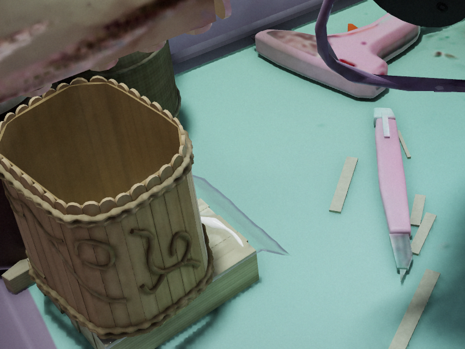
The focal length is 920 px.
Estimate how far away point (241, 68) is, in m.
0.776
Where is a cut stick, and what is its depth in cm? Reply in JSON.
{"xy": [337, 206], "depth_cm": 65.2}
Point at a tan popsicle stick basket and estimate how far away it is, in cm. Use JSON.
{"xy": [78, 143], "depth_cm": 57.5}
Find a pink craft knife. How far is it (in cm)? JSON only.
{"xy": [388, 152], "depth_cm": 67.8}
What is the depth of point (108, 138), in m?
0.578
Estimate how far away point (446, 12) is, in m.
0.399
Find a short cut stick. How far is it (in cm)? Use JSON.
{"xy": [428, 219], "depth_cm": 63.9}
